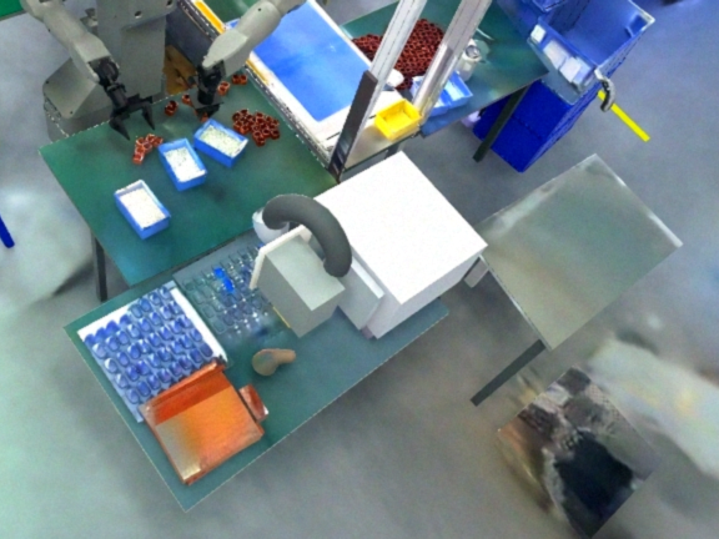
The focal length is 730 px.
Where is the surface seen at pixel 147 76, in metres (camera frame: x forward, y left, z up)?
(2.751, 0.802, 0.731)

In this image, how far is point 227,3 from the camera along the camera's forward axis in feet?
9.591

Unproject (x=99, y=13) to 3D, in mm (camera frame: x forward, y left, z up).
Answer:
(2527, 907, 894)

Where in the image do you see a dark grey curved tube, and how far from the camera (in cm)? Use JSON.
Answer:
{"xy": [277, 216], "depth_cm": 205.4}

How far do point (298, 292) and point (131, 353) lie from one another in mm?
533

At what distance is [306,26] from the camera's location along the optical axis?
116.50 inches

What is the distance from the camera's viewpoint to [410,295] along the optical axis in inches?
84.31

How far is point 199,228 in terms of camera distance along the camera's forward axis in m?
2.379

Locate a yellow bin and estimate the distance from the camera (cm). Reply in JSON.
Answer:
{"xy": [398, 122], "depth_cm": 284.4}

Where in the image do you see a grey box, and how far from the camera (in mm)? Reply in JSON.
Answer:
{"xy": [303, 307], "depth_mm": 2094}

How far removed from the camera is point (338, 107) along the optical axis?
109.80 inches

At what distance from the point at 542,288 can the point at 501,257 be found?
18.7 centimetres

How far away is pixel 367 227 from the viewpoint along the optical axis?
2.221 metres

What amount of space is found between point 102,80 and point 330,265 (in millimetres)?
967

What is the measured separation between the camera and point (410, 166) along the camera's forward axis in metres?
2.386

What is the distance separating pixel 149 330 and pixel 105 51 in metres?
0.910

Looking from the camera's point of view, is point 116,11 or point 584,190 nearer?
point 116,11

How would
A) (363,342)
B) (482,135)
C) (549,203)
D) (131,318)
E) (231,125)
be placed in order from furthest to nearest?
(482,135)
(549,203)
(231,125)
(363,342)
(131,318)

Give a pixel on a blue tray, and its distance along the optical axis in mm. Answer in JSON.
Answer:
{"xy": [130, 218], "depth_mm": 2295}

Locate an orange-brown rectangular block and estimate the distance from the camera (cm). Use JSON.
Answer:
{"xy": [191, 407], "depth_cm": 206.1}

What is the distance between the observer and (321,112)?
2752 millimetres

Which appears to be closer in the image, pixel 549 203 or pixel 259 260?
pixel 259 260
